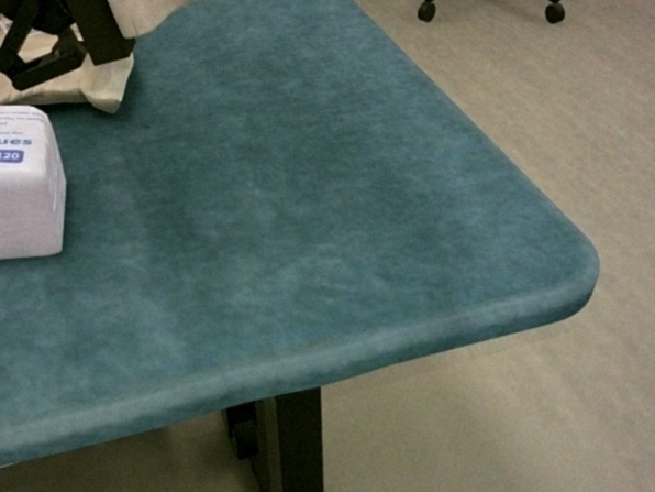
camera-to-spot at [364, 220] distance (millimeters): 814
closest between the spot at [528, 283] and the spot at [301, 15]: spot at [528, 283]
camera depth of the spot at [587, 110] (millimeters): 2396
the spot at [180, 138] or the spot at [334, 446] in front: spot at [180, 138]
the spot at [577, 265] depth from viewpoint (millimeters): 761
